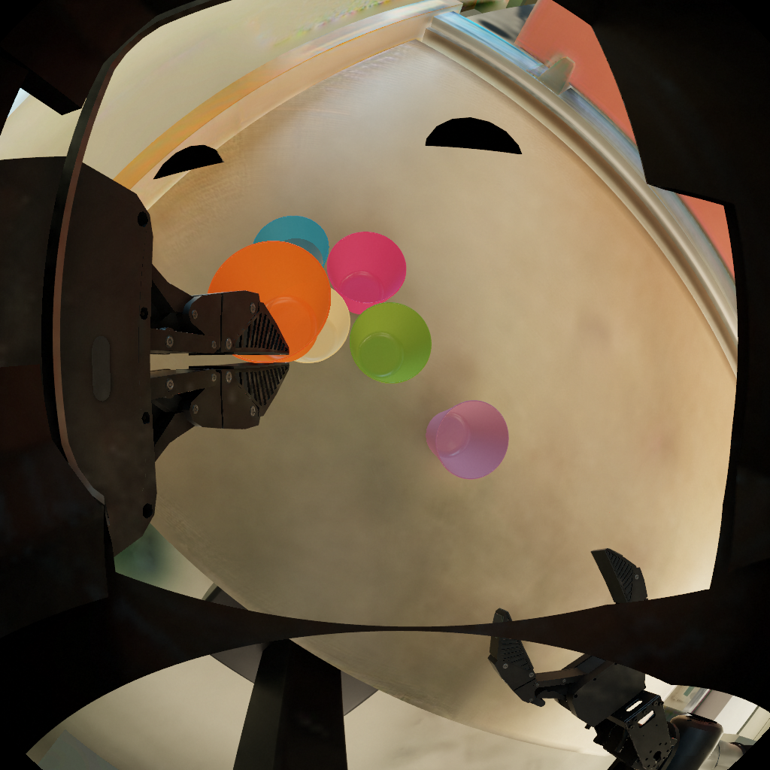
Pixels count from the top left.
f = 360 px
Would the gripper have to move left or right to meet the green cup at (378, 352)?
A) left
B) right
Answer:
B)
Compute the distance between the fingertips and the purple cup at (456, 446).
A) 11.0 inches
B) 17.1 inches
Answer:
A)
From the wrist camera, does the bright pink cup at (355, 271) show up left or right of the gripper?
A) left
B) right
Answer:
B)
Estimate how far from the lens the bright pink cup at (355, 271) is.
A) 25.9 inches
B) 16.2 inches
Answer:
B)
